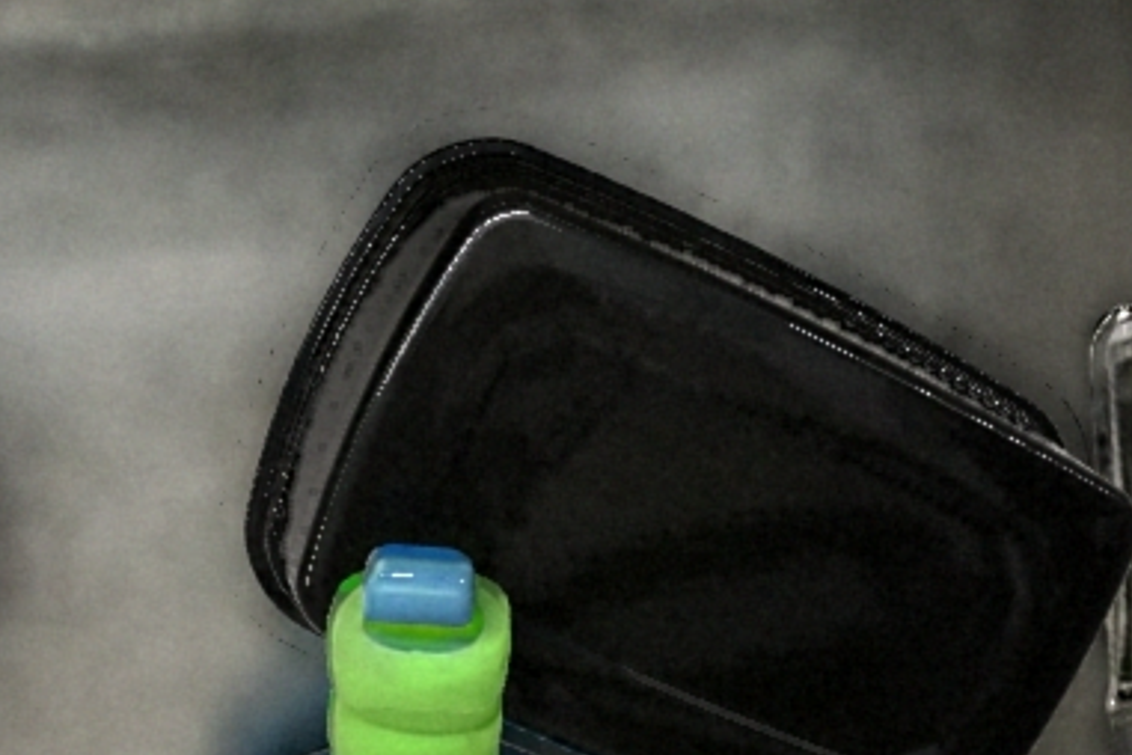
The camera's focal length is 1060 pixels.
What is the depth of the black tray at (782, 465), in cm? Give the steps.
True span ≈ 20.0 cm
Opposite edges: (306, 333), (1069, 686)
Span in pixels = √((1069 - 306)² + (686 - 333)²) = 841 px
Depth = focal length × true span / span in pixels = 1060 × 20.0 / 841 = 25.2 cm
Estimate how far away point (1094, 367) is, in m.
0.290
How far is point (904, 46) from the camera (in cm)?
27.2
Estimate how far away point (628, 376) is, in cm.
22.9
